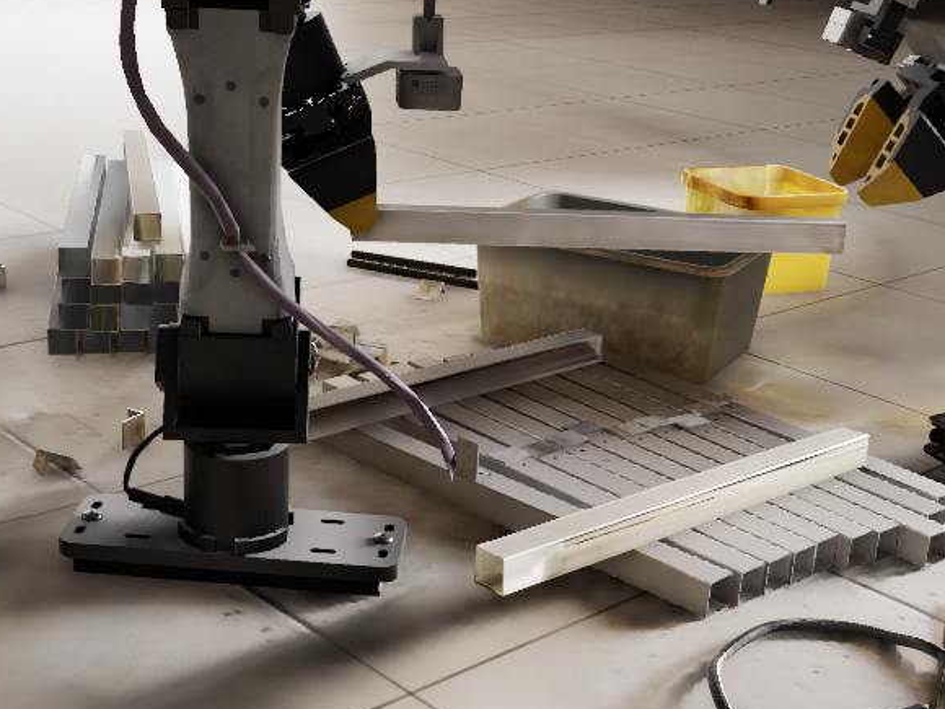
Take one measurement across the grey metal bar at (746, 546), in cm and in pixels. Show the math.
Physical size ≈ 5.9 cm
Endpoints: (717, 520), (786, 583)
Apparent size = √((786 - 717)² + (583 - 520)²) = 93 px
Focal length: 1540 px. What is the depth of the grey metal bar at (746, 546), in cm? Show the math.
Distance = focal length × physical size / apparent size = 1540 × 5.9 / 93 = 97.7 cm
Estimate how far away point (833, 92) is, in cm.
279.9
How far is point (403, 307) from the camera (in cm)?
142.4
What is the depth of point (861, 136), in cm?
110.4
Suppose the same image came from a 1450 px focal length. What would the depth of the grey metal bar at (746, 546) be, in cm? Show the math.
Distance = focal length × physical size / apparent size = 1450 × 5.9 / 93 = 92.0 cm
